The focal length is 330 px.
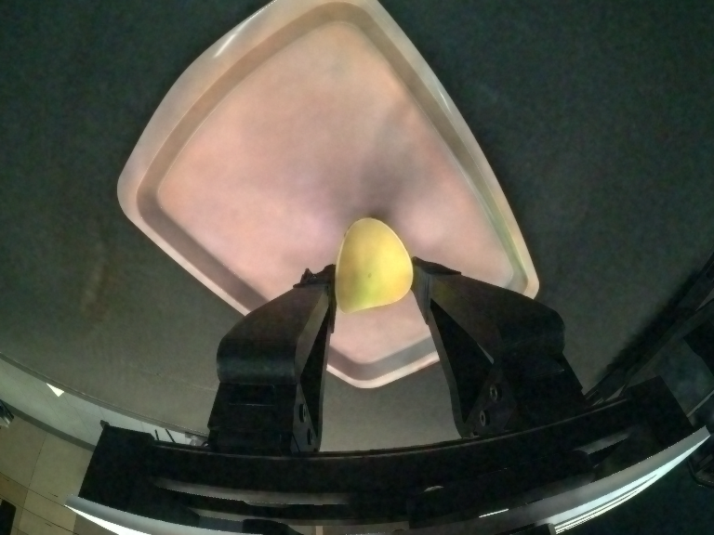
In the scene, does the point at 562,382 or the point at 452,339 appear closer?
the point at 562,382

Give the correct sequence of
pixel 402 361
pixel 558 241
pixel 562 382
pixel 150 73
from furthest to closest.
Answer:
pixel 402 361, pixel 558 241, pixel 150 73, pixel 562 382

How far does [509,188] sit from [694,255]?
10.69 inches

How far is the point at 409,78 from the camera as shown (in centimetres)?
11.7

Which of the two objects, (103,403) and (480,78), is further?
(103,403)

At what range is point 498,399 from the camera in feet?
0.230

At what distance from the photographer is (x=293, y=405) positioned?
0.217 ft

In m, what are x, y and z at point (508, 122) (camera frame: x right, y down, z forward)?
(0.073, -0.070, 0.136)

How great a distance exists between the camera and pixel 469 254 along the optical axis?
17.9 cm

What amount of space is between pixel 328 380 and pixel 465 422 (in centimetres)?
16.2

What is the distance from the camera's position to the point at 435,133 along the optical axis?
0.136 m

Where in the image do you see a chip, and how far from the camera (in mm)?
(370, 252), 136 mm

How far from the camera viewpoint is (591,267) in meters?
0.199

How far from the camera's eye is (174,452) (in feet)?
0.183

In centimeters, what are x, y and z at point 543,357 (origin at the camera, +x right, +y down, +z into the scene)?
(4.7, 2.3, 7.1)

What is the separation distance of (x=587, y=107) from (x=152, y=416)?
0.441 m

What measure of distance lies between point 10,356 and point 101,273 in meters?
0.259

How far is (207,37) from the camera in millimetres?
103
